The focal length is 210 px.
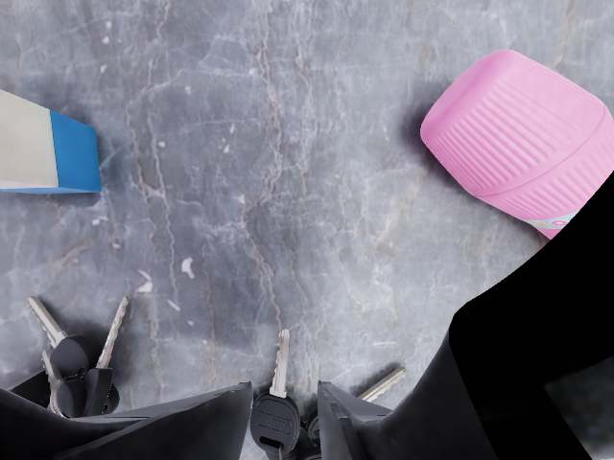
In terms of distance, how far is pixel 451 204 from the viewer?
0.113 metres

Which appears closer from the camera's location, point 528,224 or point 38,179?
point 38,179

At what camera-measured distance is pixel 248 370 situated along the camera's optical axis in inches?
4.65

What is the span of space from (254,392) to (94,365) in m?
0.079

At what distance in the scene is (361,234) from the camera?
0.114 meters

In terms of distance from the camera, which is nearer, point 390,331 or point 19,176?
point 19,176

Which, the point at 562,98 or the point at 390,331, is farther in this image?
the point at 390,331

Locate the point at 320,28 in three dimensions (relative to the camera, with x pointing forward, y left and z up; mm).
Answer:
(106, -7, 101)

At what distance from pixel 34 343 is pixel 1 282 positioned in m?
0.037

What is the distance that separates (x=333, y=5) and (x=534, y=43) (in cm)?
10.4

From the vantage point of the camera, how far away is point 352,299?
0.116 m

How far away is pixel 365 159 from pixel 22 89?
17.5 centimetres

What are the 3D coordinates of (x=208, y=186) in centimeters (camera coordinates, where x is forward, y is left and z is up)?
(11.0, 5.1, 2.3)

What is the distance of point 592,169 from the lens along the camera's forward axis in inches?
2.77

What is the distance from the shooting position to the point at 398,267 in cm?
11.5

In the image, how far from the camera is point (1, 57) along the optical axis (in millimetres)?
104

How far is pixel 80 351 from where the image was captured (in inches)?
3.99
